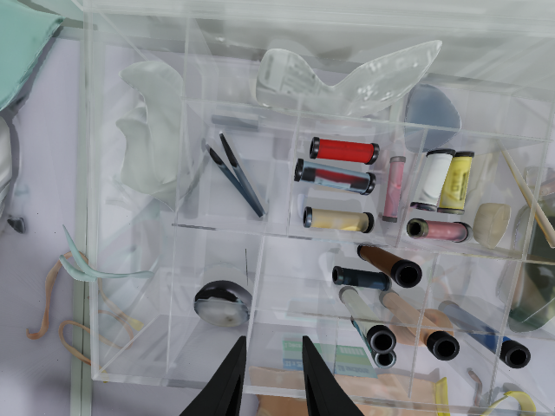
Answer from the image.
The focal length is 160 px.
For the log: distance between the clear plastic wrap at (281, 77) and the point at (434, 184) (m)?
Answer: approximately 0.152 m
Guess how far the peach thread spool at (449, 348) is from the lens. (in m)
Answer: approximately 0.112 m
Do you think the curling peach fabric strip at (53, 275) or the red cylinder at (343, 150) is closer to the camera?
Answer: the red cylinder
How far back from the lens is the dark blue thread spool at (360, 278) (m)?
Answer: approximately 0.148 m
